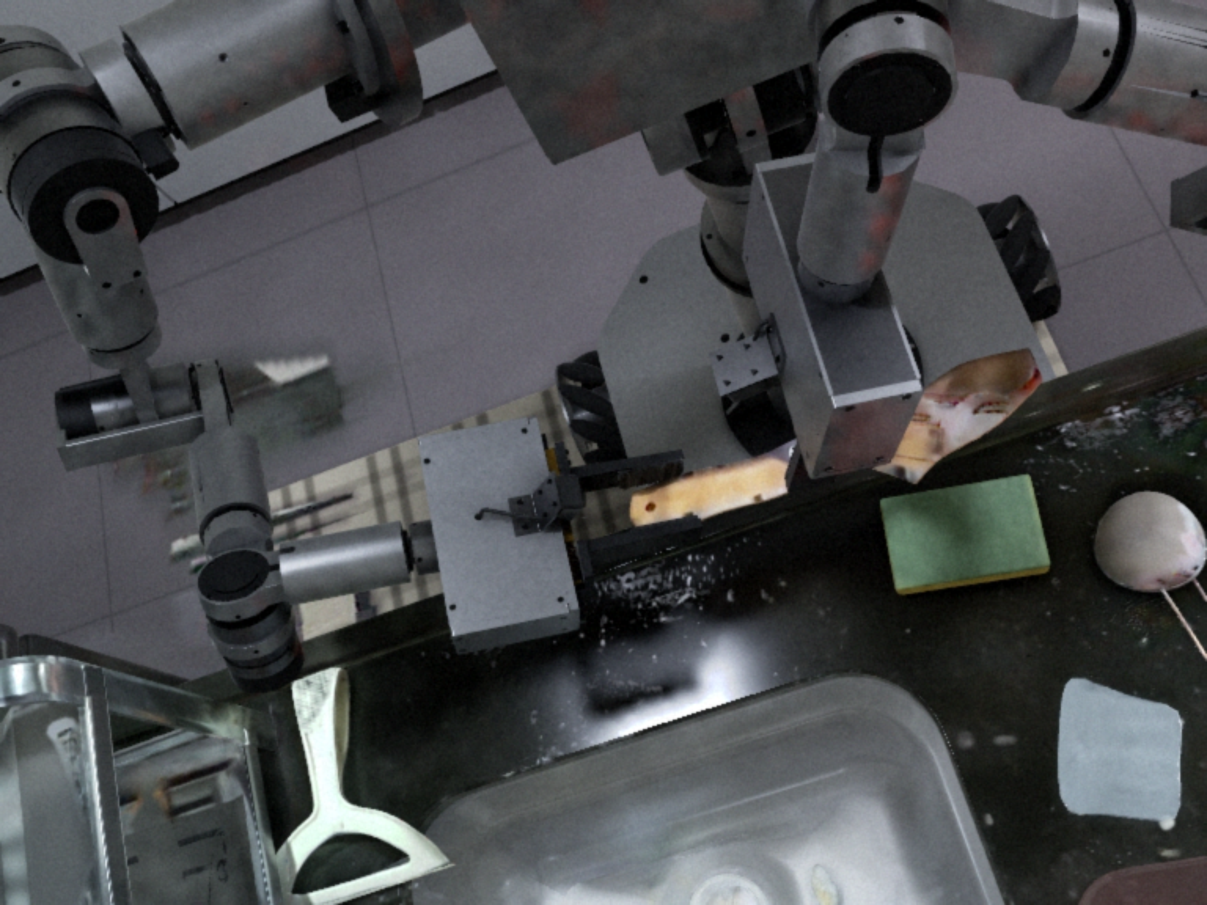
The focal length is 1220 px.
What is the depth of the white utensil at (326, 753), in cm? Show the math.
Physical span ≈ 17.9 cm
Opposite edges: (301, 678), (372, 892)
Span in the image = √((372 - 301)² + (892 - 678)²) = 225 px
Distance = focal length × physical span / span in the image = 1220 × 17.9 / 225 = 97.1 cm
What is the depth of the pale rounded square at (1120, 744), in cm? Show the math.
Physical span ≈ 8.4 cm
Opposite edges: (1116, 817), (1123, 693)
Span in the image = √((1123 - 1116)² + (817 - 693)²) = 124 px
Distance = focal length × physical span / span in the image = 1220 × 8.4 / 124 = 82.6 cm
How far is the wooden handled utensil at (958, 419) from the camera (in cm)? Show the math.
Physical span ≈ 4.8 cm
Opposite edges: (932, 382), (974, 441)
Span in the image = √((974 - 932)² + (441 - 382)²) = 72 px
Distance = focal length × physical span / span in the image = 1220 × 4.8 / 72 = 81.3 cm
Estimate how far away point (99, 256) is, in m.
0.715
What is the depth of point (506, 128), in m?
2.200
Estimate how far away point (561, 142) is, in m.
0.854
